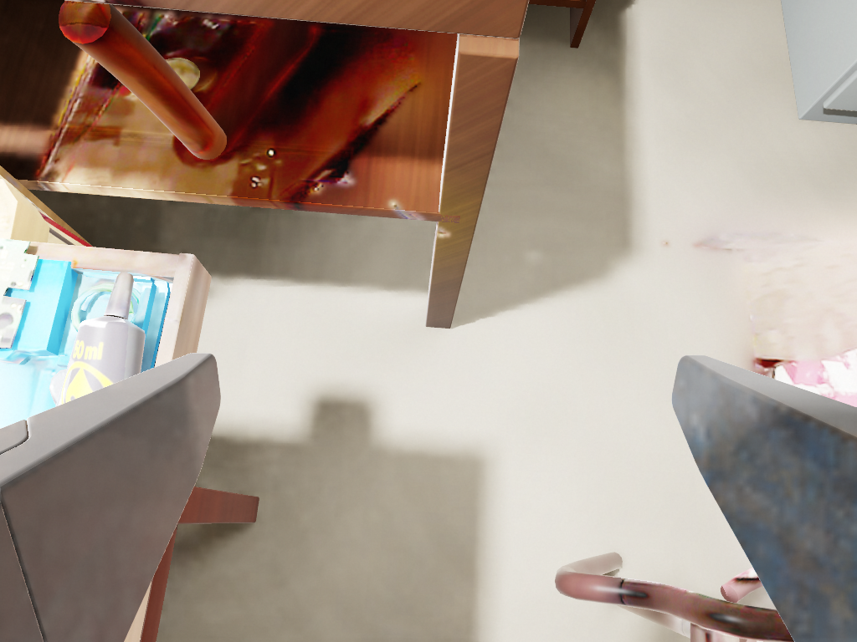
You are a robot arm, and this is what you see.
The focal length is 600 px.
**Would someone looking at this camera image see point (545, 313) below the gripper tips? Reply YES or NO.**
NO

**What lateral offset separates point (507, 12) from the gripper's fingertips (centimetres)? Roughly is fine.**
7 right

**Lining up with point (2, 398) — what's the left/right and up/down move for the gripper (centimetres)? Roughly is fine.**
21 left, 10 down

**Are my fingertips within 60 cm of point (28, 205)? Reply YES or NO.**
YES

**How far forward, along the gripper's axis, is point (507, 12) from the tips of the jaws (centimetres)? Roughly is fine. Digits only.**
42

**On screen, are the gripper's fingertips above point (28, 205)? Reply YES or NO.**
NO

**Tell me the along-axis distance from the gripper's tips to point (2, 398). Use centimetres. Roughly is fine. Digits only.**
18

